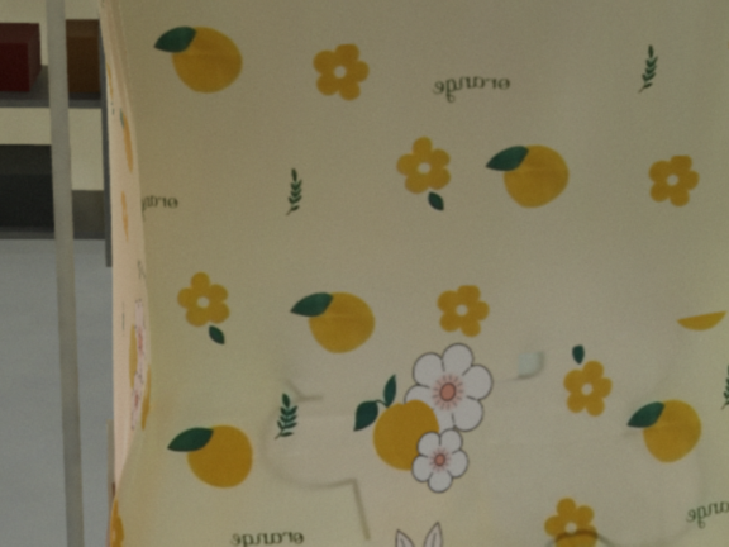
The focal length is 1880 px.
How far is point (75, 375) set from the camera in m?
2.33

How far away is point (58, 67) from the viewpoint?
7.150 feet

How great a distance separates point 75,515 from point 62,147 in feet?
1.61

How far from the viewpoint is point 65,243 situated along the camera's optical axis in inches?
88.93

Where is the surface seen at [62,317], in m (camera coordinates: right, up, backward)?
(-0.369, -0.053, -2.294)

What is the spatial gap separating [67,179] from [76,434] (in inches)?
13.32

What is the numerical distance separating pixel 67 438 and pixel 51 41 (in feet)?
1.68

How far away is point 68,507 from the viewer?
2.39m

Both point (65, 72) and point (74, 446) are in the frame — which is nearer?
point (65, 72)

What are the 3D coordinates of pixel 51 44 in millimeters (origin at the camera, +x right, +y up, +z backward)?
(-363, 265, -2170)

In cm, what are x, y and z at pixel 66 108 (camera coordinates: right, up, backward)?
(-35.0, 19.4, -220.2)

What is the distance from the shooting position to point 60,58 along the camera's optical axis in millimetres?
2176

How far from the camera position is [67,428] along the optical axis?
2.35m

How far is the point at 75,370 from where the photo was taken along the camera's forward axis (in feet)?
7.62

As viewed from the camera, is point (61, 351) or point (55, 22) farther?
point (61, 351)

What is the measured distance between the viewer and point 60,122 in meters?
2.20

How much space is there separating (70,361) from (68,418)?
78 mm

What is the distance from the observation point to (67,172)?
2230 millimetres

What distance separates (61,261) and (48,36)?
278mm

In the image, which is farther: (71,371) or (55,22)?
(71,371)
